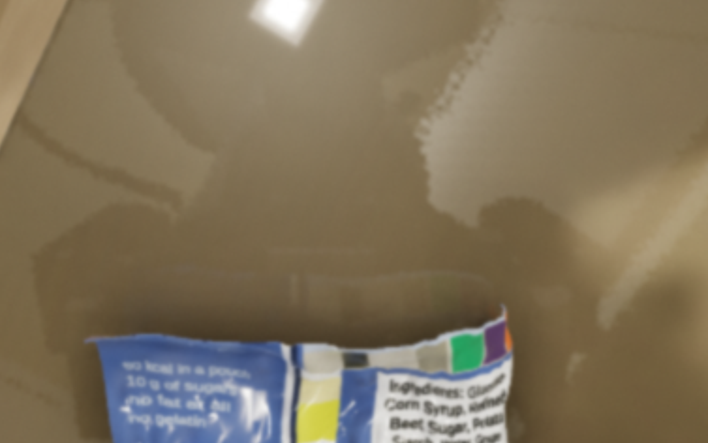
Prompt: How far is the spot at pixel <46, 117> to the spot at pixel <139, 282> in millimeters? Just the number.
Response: 28

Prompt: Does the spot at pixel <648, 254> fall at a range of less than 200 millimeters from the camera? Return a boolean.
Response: true

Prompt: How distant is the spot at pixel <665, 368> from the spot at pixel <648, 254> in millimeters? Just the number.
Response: 20

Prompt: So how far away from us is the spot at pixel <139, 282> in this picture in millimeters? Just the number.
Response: 114

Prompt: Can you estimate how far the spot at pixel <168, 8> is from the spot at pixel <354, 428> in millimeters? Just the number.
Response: 66

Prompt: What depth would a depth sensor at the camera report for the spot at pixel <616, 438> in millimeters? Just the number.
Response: 125

